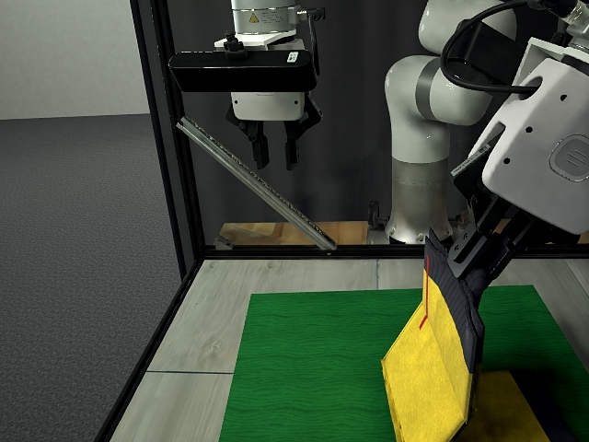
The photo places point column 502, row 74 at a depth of 0.45 metres.
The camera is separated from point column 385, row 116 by 1.36 metres.
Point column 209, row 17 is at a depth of 1.38 metres.
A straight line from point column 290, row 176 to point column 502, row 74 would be 1.07 metres long.
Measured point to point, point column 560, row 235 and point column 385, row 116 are 0.97 metres apart.
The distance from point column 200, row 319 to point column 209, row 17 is 0.85 metres.
